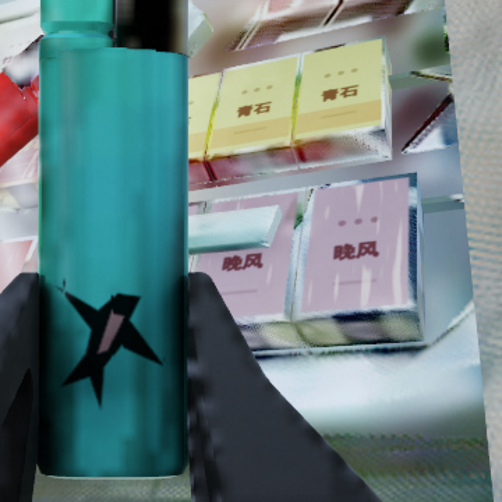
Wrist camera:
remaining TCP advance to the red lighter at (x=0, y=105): 4 inches
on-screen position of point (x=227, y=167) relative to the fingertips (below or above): above
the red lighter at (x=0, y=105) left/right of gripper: left
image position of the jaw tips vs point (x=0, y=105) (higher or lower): lower
